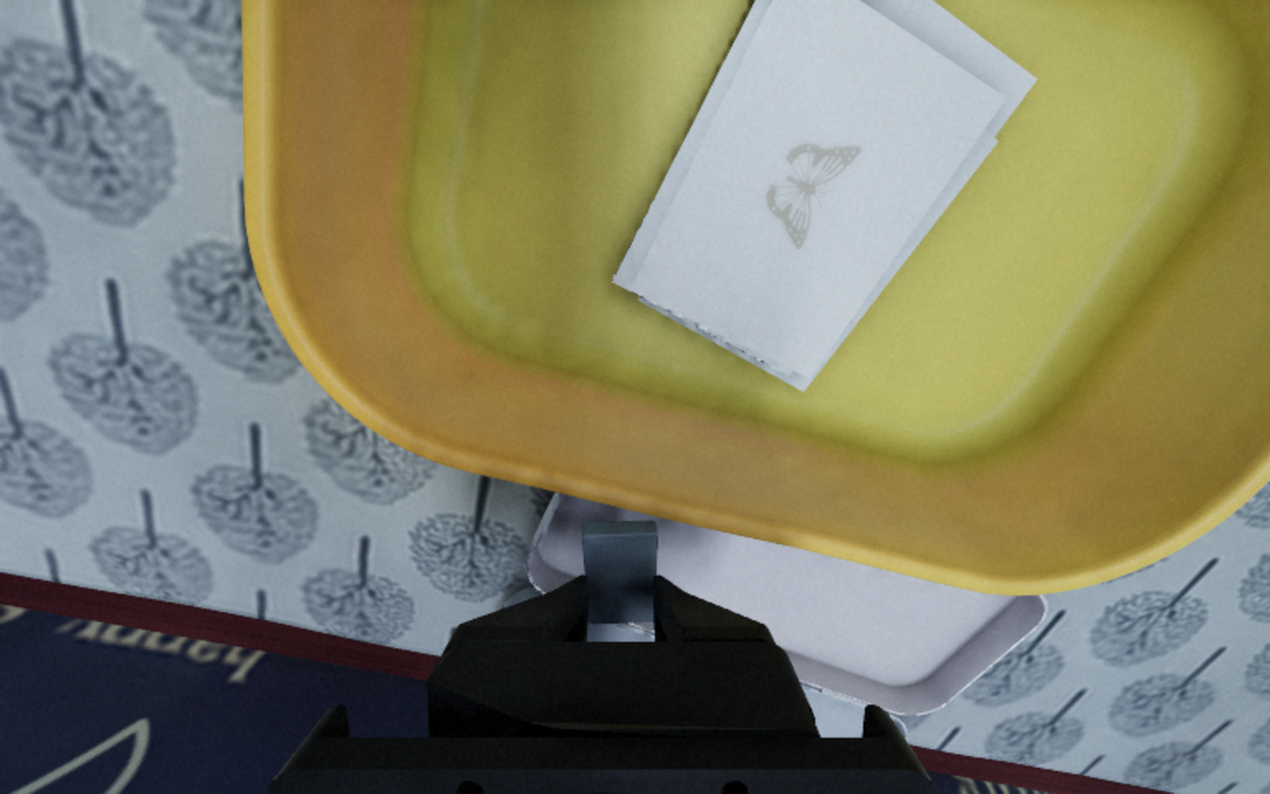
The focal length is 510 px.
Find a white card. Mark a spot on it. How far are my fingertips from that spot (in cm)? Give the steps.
Where the fingertips would meet: pixel (621, 592), depth: about 18.2 cm
White card: pixel (840, 126), depth: about 13.9 cm
Forward = object depth - fingertip depth = 13.9 - 18.2 = -4.3 cm
Right of the fingertips: about 6.1 cm
Down from the fingertips: about -14.3 cm
Straight-line distance = sqrt(forward^2 + right^2 + down^2) = sqrt((-4.3)^2 + 6.1^2 + (-14.3)^2) = 16.1 cm
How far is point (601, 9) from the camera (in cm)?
13.7
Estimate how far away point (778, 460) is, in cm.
16.1
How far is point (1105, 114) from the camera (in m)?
0.147
